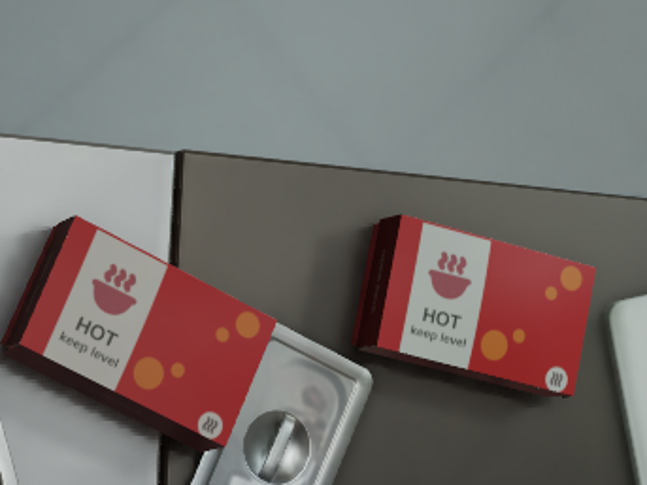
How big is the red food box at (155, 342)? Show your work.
Actual span ≈ 18.4 cm
Endpoints: (28, 279), (248, 389)
Span in the image = √((248 − 28)² + (389 − 279)²) = 246 px
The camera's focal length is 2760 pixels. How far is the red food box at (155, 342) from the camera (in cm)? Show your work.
Depth = focal length × actual span / span in the image = 2760 × 18.4 / 246 = 206.4 cm
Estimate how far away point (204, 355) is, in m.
2.057
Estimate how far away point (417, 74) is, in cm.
310.2
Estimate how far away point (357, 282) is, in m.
2.184
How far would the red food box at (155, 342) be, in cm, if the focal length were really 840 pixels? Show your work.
Depth = focal length × actual span / span in the image = 840 × 18.4 / 246 = 62.8 cm
